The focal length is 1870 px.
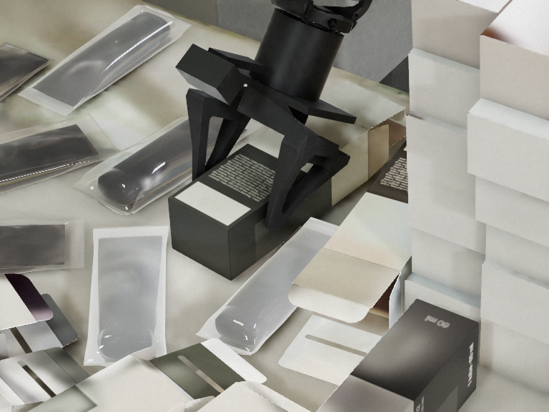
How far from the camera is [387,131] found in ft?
4.946

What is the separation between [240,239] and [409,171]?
180 millimetres

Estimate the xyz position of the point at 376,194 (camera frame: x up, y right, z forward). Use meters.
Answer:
(0.008, 0.077, 1.421)

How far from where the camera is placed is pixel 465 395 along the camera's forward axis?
130.8 cm

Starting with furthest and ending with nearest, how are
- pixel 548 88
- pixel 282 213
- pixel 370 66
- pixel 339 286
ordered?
pixel 370 66 > pixel 282 213 > pixel 339 286 > pixel 548 88

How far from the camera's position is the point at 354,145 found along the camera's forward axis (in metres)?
1.482

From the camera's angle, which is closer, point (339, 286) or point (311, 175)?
point (339, 286)

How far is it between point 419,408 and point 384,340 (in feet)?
0.192

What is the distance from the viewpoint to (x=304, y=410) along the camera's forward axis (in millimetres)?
1252

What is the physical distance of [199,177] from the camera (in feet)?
4.746

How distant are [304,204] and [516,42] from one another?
35.6 centimetres

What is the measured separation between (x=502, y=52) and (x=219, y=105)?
1.142 feet

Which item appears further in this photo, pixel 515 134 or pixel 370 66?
pixel 370 66

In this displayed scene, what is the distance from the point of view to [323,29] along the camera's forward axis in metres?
1.404

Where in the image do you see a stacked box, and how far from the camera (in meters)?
[526, 313], 1.283 meters

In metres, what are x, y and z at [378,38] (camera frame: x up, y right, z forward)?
(0.174, 0.108, 1.952)

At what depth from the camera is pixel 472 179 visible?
1.254m

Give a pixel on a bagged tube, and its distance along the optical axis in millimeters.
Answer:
(86, 64), 1626 millimeters

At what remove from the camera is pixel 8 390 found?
1.279 meters
